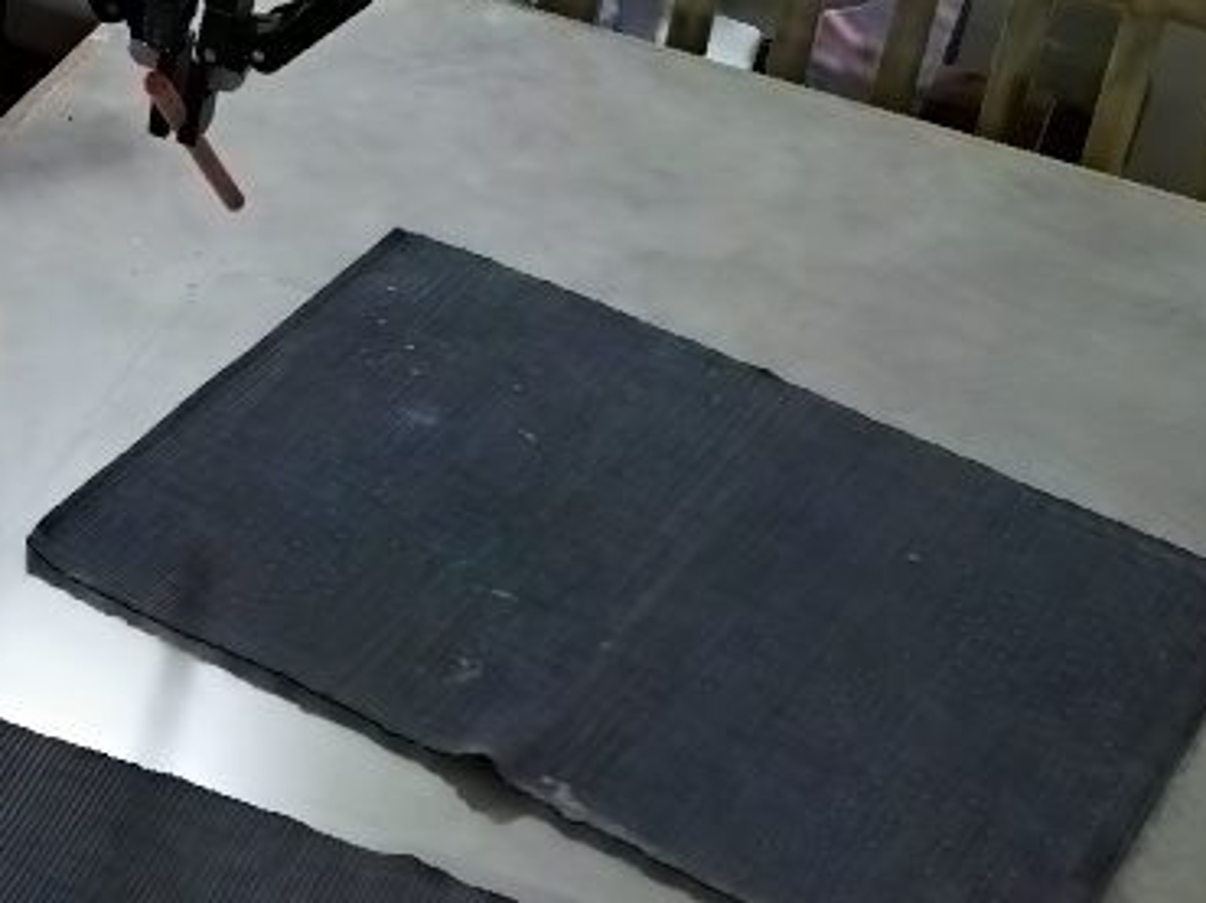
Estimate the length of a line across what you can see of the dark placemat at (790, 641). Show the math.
True span: about 43.4 cm
Opposite edges: (227, 365), (1150, 818)
Apparent span = sqrt((1150 - 227)^2 + (818 - 365)^2) = 1028 px
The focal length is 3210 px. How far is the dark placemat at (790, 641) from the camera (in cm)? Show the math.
Depth = focal length * true span / apparent span = 3210 * 43.4 / 1028 = 135.5 cm
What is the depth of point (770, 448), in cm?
141.5
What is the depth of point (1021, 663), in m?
1.306
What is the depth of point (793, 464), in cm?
140.6
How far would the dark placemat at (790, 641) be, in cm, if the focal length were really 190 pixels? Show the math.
Depth = focal length * true span / apparent span = 190 * 43.4 / 1028 = 8.0 cm
